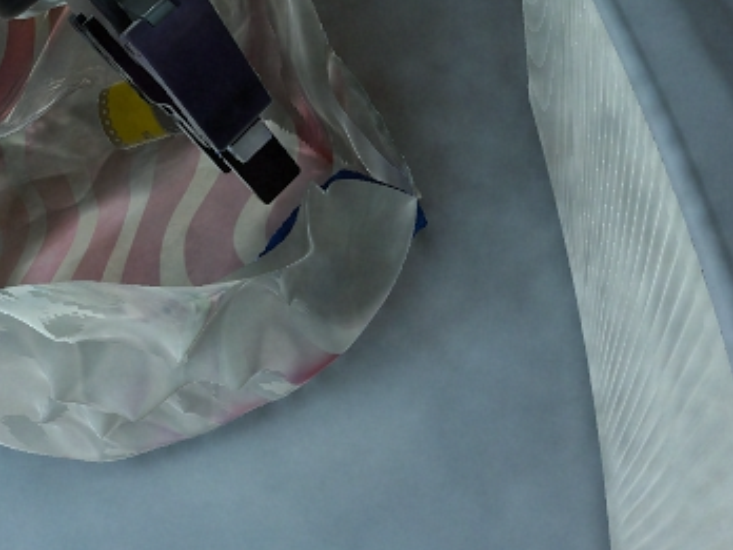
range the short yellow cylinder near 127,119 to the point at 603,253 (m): 0.316
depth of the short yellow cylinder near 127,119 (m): 0.397
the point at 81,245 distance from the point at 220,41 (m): 0.251
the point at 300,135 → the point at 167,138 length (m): 0.109
